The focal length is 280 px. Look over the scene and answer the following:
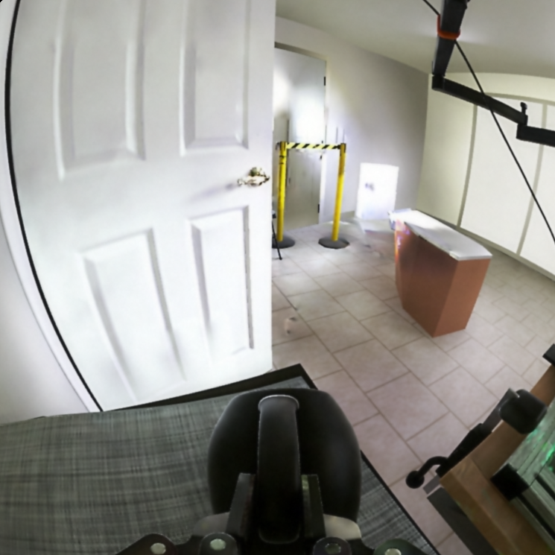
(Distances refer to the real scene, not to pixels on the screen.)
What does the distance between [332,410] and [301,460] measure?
0.042 meters

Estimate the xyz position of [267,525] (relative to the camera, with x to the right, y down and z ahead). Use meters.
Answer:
(-0.005, 0.101, 0.083)

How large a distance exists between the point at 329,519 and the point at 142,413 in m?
0.248

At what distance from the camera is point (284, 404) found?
0.454 ft

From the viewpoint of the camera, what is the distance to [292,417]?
0.123m

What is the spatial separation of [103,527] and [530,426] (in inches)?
16.91

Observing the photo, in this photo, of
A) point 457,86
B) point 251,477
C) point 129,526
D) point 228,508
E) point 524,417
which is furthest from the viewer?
point 457,86

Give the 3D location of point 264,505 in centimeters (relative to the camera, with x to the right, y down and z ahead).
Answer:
(-0.6, 9.1, 8.7)

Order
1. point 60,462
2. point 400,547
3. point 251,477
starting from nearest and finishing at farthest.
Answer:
point 400,547 → point 251,477 → point 60,462

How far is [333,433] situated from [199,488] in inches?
5.93

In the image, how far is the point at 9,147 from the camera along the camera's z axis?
37.1cm

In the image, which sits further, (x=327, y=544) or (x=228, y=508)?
(x=228, y=508)

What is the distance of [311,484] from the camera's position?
9.3 centimetres

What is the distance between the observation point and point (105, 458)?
19.2 cm

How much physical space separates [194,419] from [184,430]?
0.72 inches

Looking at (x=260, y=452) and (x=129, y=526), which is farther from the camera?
(x=129, y=526)

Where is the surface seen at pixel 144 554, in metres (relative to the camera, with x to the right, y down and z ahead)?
(-0.041, 0.082, 0.048)

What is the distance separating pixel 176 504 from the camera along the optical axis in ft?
0.575

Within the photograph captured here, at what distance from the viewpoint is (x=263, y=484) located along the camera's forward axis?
9.2cm

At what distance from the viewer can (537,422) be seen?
0.610 feet

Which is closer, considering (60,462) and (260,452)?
(260,452)

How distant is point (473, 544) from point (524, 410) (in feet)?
0.623

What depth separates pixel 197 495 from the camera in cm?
18.8
